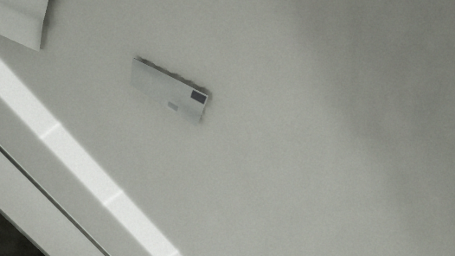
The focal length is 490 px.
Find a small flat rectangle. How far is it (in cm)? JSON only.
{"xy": [163, 93], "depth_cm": 15.1}
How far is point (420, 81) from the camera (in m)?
0.15
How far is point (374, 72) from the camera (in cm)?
15.4
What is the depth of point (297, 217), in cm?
17.3
